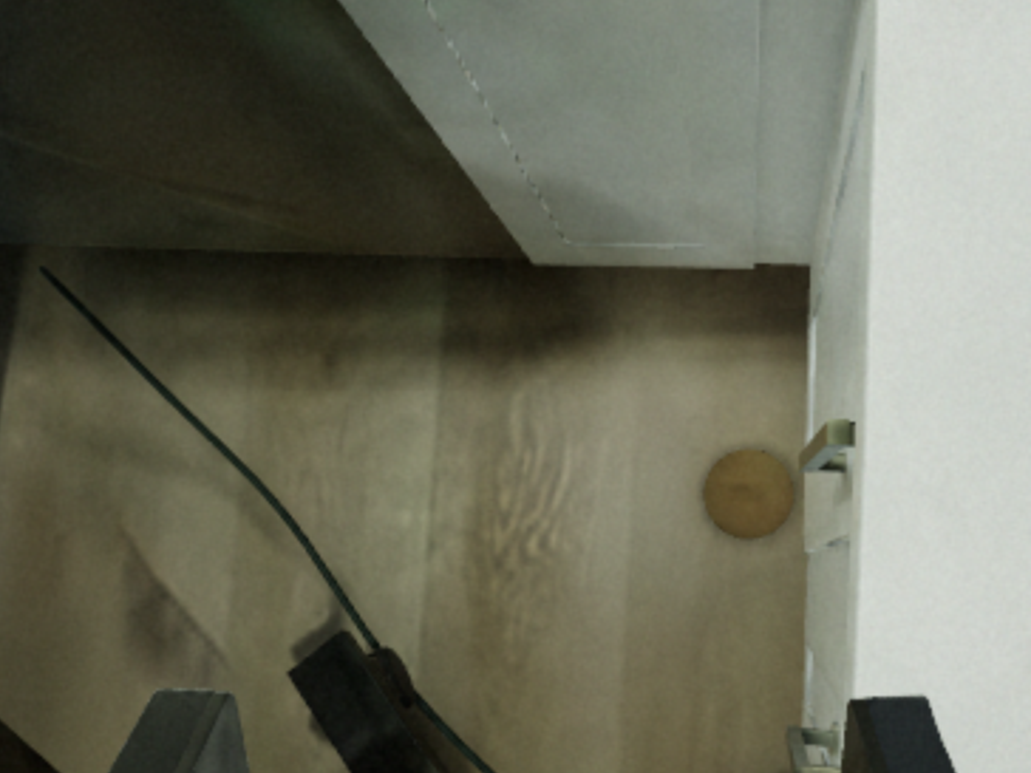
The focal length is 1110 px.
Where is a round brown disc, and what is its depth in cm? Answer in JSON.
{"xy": [746, 477], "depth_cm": 121.6}
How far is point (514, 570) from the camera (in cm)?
124.6
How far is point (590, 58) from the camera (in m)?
0.668
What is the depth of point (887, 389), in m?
0.312
